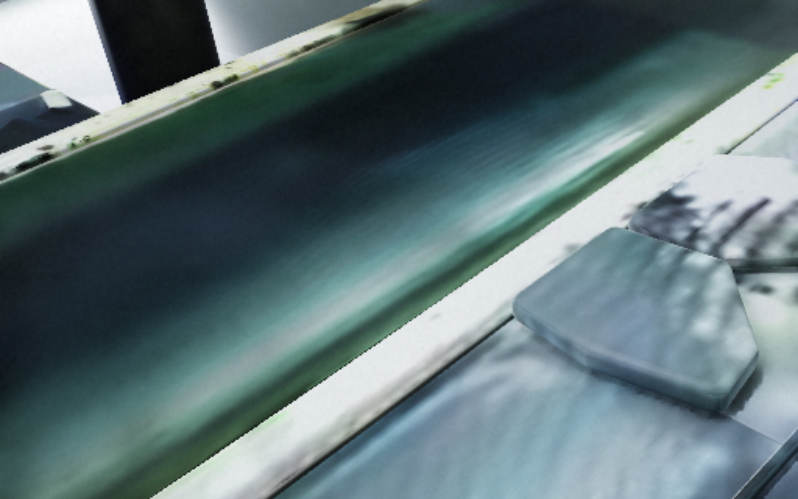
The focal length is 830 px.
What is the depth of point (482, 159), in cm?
65.6
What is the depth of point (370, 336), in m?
0.490
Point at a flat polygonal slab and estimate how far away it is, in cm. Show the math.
Pixel: (614, 281)
Opposite edges: (545, 274), (758, 351)
Span in the image = √((758 - 545)² + (351 - 274)²) = 226 px
True span ≈ 12.2 cm
Depth = focal length × true span / span in the image = 830 × 12.2 / 226 = 44.8 cm
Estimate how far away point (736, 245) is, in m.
0.493
